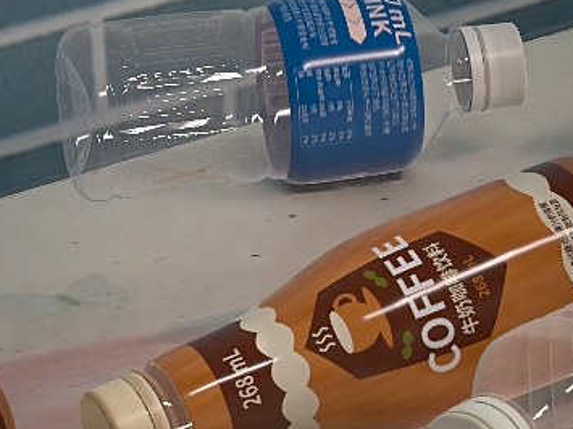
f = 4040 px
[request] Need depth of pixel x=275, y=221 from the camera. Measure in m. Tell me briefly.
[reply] Pixel x=275, y=221 lies at roughly 1.35 m from the camera.
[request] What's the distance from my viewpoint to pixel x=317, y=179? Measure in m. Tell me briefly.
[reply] Pixel x=317, y=179 sits 1.39 m from the camera.
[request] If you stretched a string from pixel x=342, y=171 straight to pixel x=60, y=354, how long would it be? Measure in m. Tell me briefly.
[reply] As the crow flies, pixel x=342, y=171 to pixel x=60, y=354 is 0.19 m.
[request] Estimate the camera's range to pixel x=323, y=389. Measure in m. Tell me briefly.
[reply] From the viewpoint of this photo, pixel x=323, y=389 is 1.10 m away.
